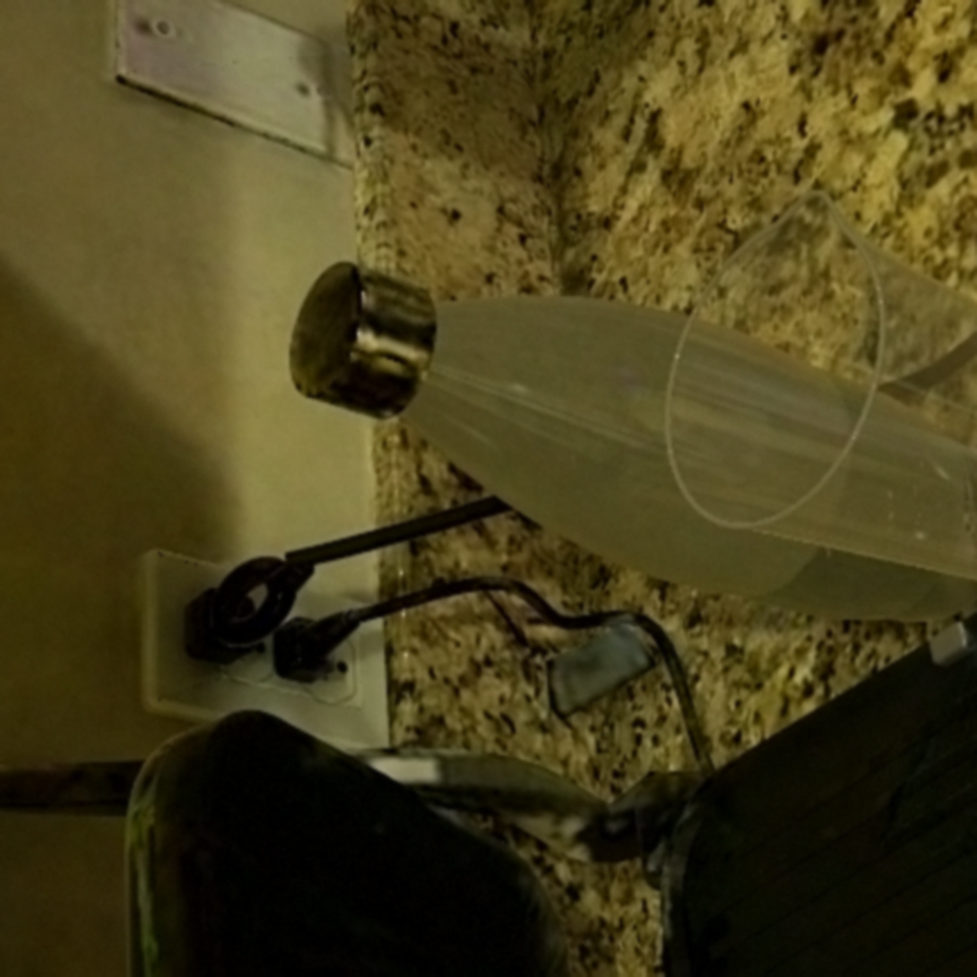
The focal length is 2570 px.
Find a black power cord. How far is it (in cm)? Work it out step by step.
Position in the image: (211, 614)
Edge pixels: (192, 599), (351, 633)
Size in the image = √((351 - 192)² + (633 - 599)²) = 163 px
Actual size ≈ 6.3 cm
Distance = focal length · actual size / size in the image = 2570 · 6.3 / 163 = 99.3 cm
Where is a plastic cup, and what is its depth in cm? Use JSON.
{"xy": [837, 387], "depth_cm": 86.1}
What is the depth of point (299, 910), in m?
0.790
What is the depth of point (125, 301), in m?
1.065
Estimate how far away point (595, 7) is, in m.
1.248
